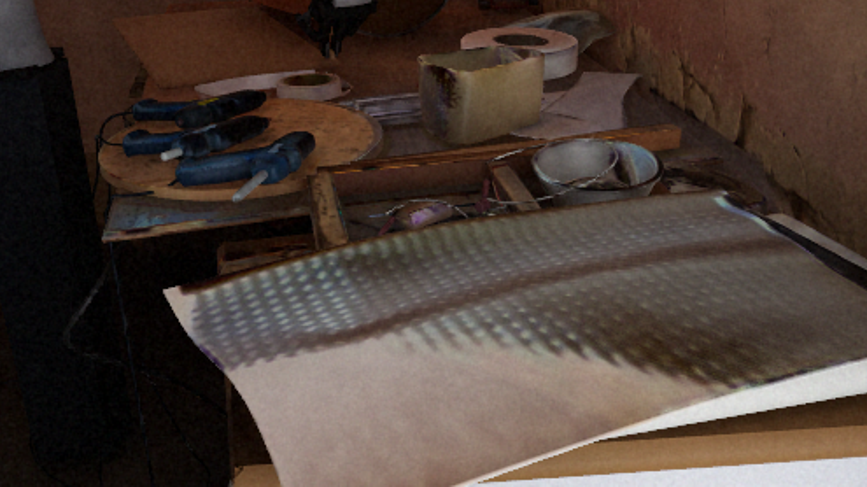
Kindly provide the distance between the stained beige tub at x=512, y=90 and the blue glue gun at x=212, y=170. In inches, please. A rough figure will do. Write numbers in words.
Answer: Seventeen inches.
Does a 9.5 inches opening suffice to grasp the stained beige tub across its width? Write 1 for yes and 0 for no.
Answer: 1
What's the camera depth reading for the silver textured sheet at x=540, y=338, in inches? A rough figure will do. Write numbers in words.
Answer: Twenty-six inches.
